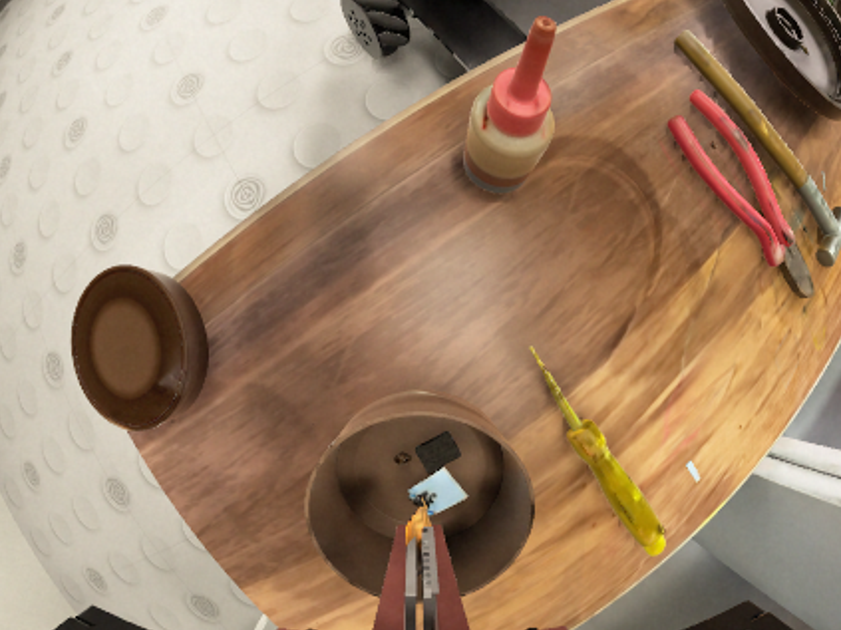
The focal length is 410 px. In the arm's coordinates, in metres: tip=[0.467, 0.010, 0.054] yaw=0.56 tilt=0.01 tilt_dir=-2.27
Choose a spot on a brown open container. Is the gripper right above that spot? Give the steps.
Brown open container: pixel (502, 523)
Where the gripper would land: (419, 470)
Error right in the picture ≈ 0.042 m
Error up in the picture ≈ -0.020 m
Picture right, in the arm's axes = (cos(yaw), sin(yaw)) = (cos(0.56), sin(0.56)) = (0.847, 0.531)
Picture up, in the arm's axes = (-sin(yaw), cos(yaw)) = (-0.531, 0.847)
Move = error right × picture right + error up × picture up = 0.042 × (0.847, 0.531) + (-0.020) × (-0.531, 0.847) = (0.046, 0.005) m
Goal = tip + move = (0.467, 0.010) + (0.046, 0.005) = (0.513, 0.015) m
Distance to move = √(0.046² + 0.005²) = 0.046 m
Lined up (within 0.02 m)? 0.046 ≥ 0.02, so no
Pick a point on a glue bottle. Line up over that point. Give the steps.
Glue bottle: pixel (492, 150)
Where the gripper would land: (419, 470)
Error right in the picture ≈ 0.032 m
Error up in the picture ≈ 0.157 m
Picture right, in the arm's axes = (cos(yaw), sin(yaw)) = (cos(0.56), sin(0.56)) = (0.847, 0.531)
Picture up, in the arm's axes = (-sin(yaw), cos(yaw)) = (-0.531, 0.847)
Move = error right × picture right + error up × picture up = 0.032 × (0.847, 0.531) + 0.157 × (-0.531, 0.847) = (-0.056, 0.150) m
Goal = tip + move = (0.467, 0.010) + (-0.056, 0.150) = (0.411, 0.160) m
Distance to move = √((-0.056)² + 0.150²) = 0.160 m
Lined up to begin with (within 0.02 m)? 0.160 ≥ 0.02, so no
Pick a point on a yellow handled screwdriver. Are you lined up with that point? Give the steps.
Yellow handled screwdriver: pixel (617, 483)
Where the gripper would land: (419, 470)
Error right in the picture ≈ 0.112 m
Error up in the picture ≈ -0.014 m
Picture right, in the arm's axes = (cos(yaw), sin(yaw)) = (cos(0.56), sin(0.56)) = (0.847, 0.531)
Picture up, in the arm's axes = (-sin(yaw), cos(yaw)) = (-0.531, 0.847)
Move = error right × picture right + error up × picture up = 0.112 × (0.847, 0.531) + (-0.014) × (-0.531, 0.847) = (0.102, 0.048) m
Goal = tip + move = (0.467, 0.010) + (0.102, 0.048) = (0.569, 0.058) m
Distance to move = √(0.102² + 0.048²) = 0.113 m
Lined up (within 0.02 m)? 0.113 ≥ 0.02, so no
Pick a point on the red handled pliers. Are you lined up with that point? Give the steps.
Red handled pliers: pixel (780, 239)
Where the gripper would land: (419, 470)
Error right in the picture ≈ 0.264 m
Error up in the picture ≈ 0.129 m
Picture right, in the arm's axes = (cos(yaw), sin(yaw)) = (cos(0.56), sin(0.56)) = (0.847, 0.531)
Picture up, in the arm's axes = (-sin(yaw), cos(yaw)) = (-0.531, 0.847)
Move = error right × picture right + error up × picture up = 0.264 × (0.847, 0.531) + 0.129 × (-0.531, 0.847) = (0.155, 0.249) m
Goal = tip + move = (0.467, 0.010) + (0.155, 0.249) = (0.622, 0.259) m
Distance to move = √(0.155² + 0.249²) = 0.293 m
Lined up (within 0.02 m)? 0.293 ≥ 0.02, so no
